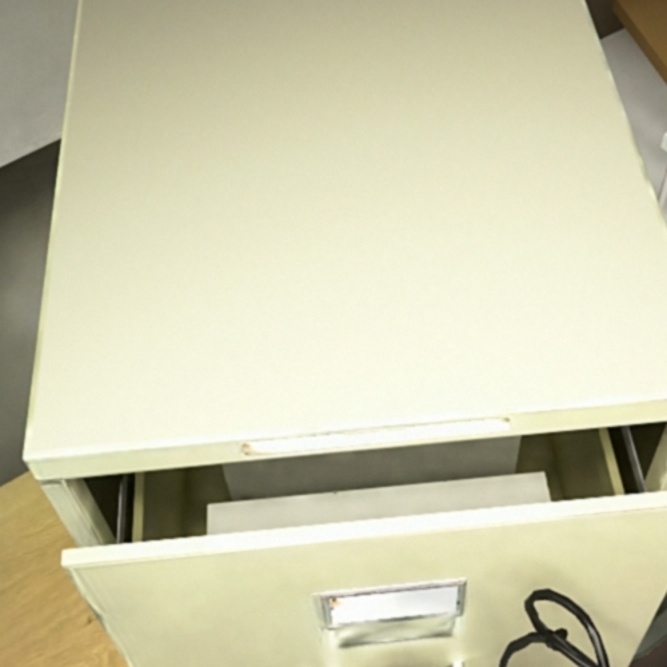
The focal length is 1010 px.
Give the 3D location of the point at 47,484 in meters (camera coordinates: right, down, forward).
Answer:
(-0.159, 0.084, 0.563)

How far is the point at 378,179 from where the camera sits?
65.5cm

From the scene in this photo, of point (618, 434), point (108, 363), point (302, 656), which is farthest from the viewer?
point (618, 434)

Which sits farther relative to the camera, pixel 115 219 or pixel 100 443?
pixel 115 219

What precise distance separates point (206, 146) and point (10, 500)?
2.919 ft

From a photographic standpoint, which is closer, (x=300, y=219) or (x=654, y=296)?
(x=654, y=296)

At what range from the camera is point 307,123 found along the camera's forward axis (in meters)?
0.69

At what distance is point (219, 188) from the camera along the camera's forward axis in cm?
65.8

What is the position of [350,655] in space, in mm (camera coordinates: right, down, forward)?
(11, 215, 662)

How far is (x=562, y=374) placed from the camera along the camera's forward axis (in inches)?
21.74

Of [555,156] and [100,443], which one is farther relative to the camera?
[555,156]

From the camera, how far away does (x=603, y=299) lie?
0.58m

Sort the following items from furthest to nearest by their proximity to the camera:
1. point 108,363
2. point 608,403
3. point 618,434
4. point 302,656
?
point 618,434, point 302,656, point 108,363, point 608,403

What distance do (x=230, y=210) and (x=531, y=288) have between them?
196mm

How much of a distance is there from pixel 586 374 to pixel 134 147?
0.34 m

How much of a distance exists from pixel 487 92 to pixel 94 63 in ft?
0.93

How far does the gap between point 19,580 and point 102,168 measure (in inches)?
32.81

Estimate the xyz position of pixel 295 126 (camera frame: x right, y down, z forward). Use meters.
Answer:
(-0.025, -0.140, 0.691)

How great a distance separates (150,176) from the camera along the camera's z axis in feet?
2.19

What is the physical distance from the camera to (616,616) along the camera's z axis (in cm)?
64.4

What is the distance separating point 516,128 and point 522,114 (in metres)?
0.01

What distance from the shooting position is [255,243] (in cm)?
62.6

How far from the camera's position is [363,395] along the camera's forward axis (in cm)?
55.1
